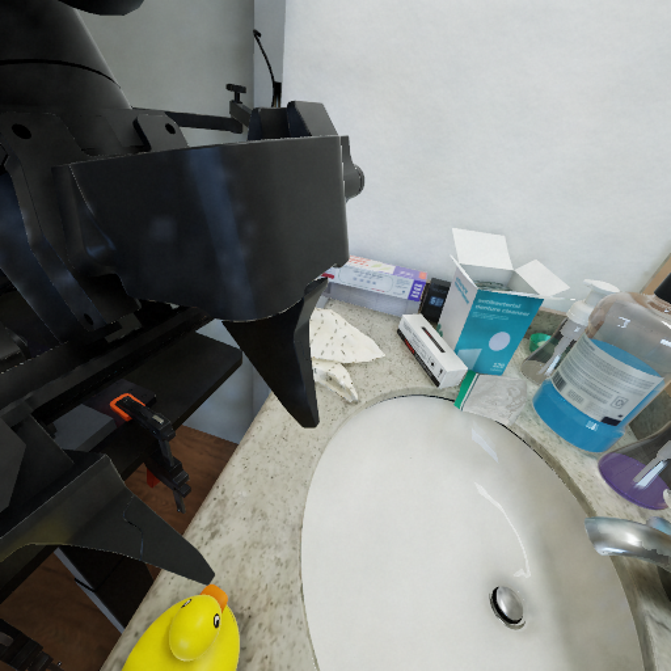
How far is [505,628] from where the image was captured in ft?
1.352

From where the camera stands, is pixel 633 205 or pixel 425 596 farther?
pixel 633 205

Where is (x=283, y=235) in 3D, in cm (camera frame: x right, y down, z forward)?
(-1.0, -1.9, 6.4)

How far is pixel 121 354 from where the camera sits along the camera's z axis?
94 mm

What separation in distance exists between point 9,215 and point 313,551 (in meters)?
0.429

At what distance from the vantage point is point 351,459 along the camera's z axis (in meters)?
0.501

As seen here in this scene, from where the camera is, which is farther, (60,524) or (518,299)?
(518,299)

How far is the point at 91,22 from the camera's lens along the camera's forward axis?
0.658 meters

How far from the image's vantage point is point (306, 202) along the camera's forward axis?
6.9 cm

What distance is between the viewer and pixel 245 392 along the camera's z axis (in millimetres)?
1161

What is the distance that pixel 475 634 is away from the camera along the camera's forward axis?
397mm

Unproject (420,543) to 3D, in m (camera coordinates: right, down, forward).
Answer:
(0.118, 0.290, 0.458)

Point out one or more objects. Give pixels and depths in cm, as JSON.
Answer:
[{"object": "open teal white box", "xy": [499, 316], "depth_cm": 51.1}, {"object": "blue mouthwash bottle", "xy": [610, 344], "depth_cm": 40.8}, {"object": "basin drain stopper", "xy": [511, 607], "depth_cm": 42.3}]

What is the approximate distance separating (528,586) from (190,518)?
3.396ft

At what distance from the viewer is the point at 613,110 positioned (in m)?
0.490

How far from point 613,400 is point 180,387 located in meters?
0.606

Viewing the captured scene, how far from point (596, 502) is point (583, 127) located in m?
0.543

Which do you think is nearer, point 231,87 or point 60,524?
point 60,524
